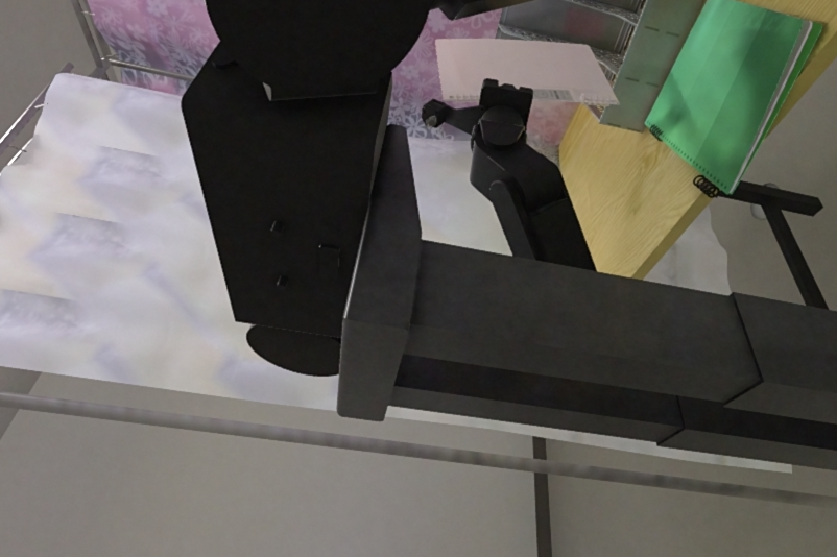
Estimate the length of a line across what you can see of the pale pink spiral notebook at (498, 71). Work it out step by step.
Physical size: about 26.0 cm
Edges: (439, 70), (604, 73)
Size in the image = sqrt((604 - 439)^2 + (73 - 70)^2) = 165 px
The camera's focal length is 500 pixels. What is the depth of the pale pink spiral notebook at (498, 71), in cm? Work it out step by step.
Depth = focal length * physical size / size in the image = 500 * 26.0 / 165 = 78.8 cm
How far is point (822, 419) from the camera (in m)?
0.386
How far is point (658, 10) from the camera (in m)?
0.795
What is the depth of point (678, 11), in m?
0.797
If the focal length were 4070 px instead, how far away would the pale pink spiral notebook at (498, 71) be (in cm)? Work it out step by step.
Depth = focal length * physical size / size in the image = 4070 * 26.0 / 165 = 641.3 cm
